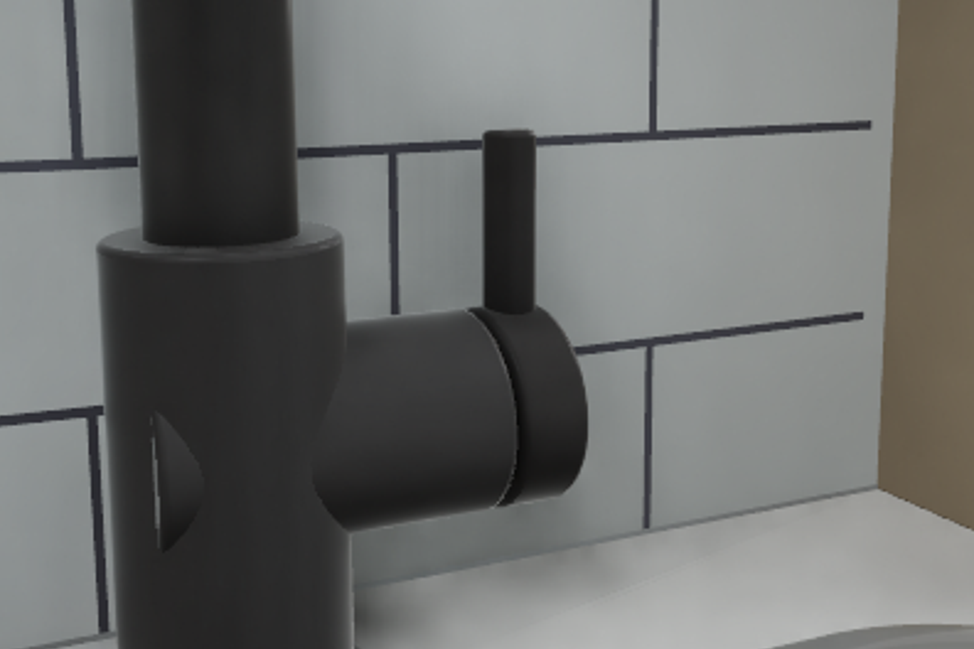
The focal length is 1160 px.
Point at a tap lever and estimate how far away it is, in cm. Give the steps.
Pixel: (557, 441)
Opposite edges: (496, 128), (547, 498)
Size in the image = sqrt((547 - 496)^2 + (498 - 128)^2) = 373 px
True size: about 5.2 cm
Distance = focal length * true size / size in the image = 1160 * 5.2 / 373 = 16.2 cm
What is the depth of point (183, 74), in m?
0.138
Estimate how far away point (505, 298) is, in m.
0.163
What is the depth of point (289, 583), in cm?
14.3
